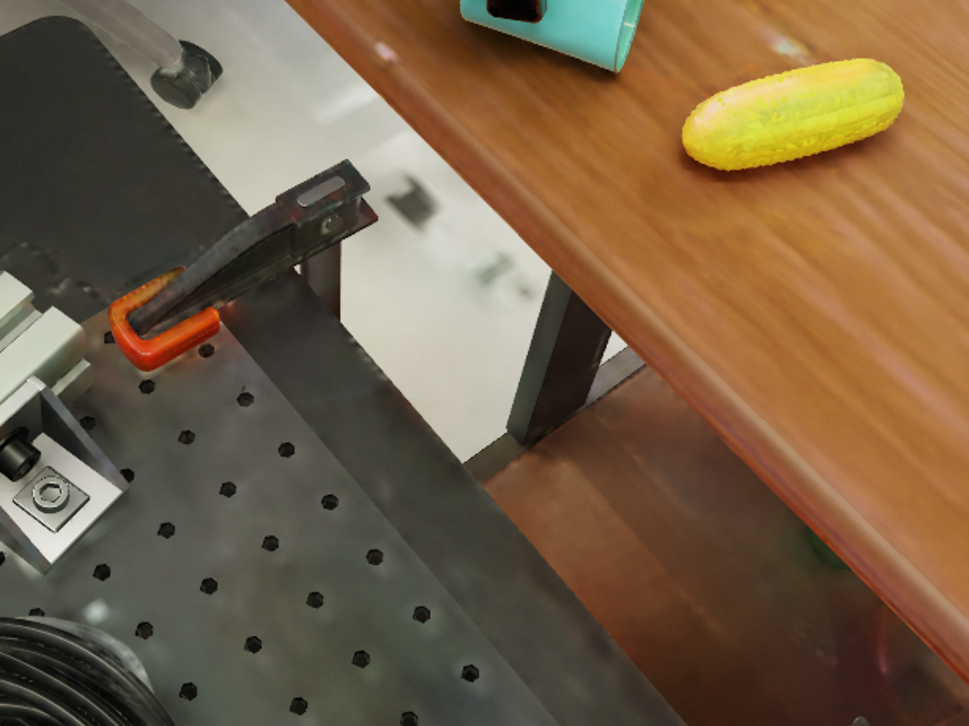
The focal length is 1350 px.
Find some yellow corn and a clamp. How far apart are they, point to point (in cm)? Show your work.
Yellow corn: pixel (746, 131), depth ~ 49.6 cm
Clamp: pixel (222, 274), depth ~ 49.4 cm
Difference in the image plane ~ 19.9 cm
Depth difference = 49.6 - 49.4 = 0.2 cm
Straight-line distance = sqrt(difference in the image plane**2 + depth difference**2) = sqrt(19.9**2 + 0.2**2) = 19.9 cm
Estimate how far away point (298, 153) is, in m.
1.488
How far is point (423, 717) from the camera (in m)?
0.432
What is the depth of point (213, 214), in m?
0.548
